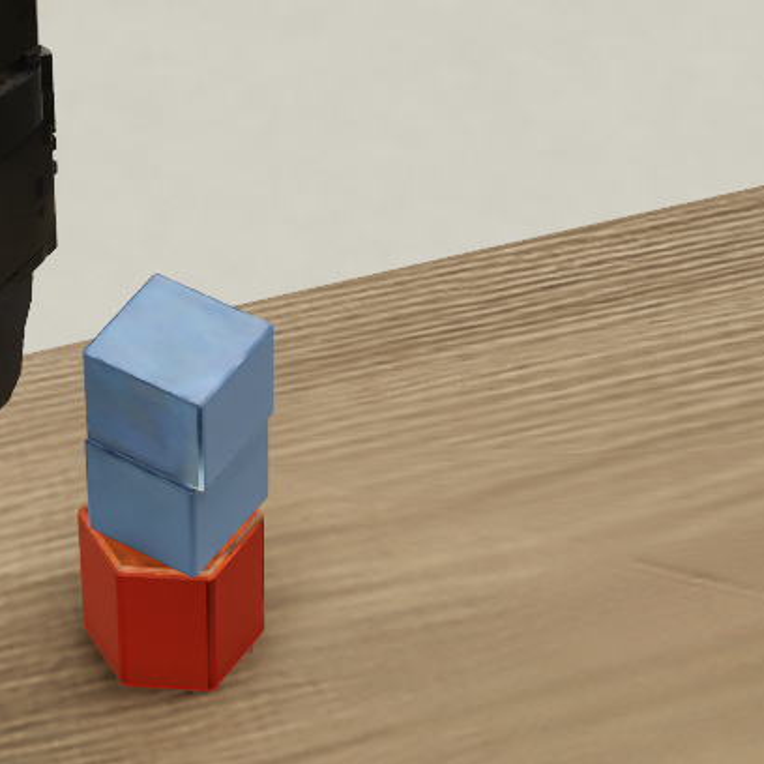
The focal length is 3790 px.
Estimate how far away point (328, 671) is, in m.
0.872
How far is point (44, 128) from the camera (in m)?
0.679
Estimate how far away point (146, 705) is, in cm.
86.8
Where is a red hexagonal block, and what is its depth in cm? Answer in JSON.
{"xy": [126, 585], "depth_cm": 84.4}
